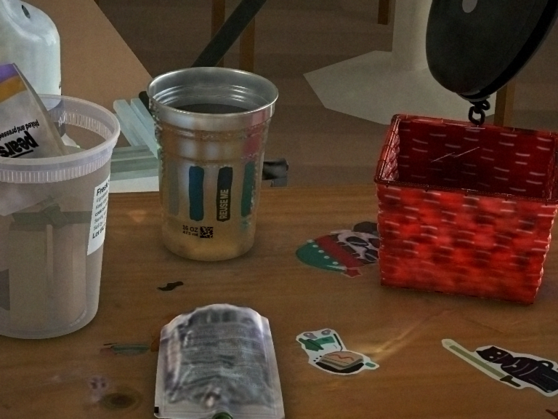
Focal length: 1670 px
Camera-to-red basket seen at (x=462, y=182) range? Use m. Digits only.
1.30
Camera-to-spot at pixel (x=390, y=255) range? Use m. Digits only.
1.21
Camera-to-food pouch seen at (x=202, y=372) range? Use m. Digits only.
1.07
